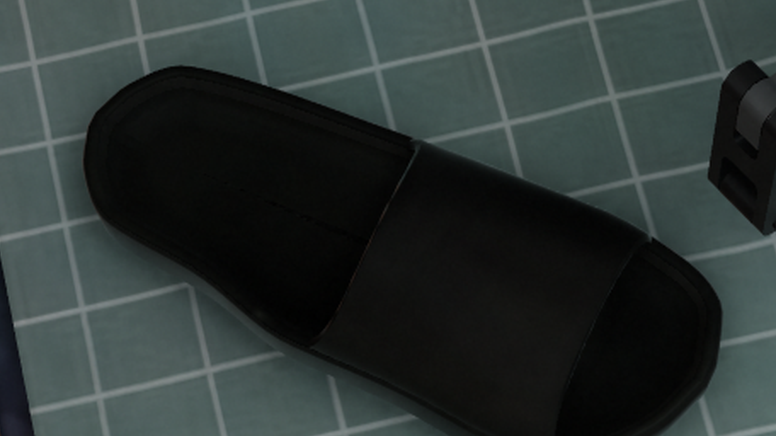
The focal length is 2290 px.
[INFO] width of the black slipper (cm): 10
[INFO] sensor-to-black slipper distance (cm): 88
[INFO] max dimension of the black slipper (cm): 27
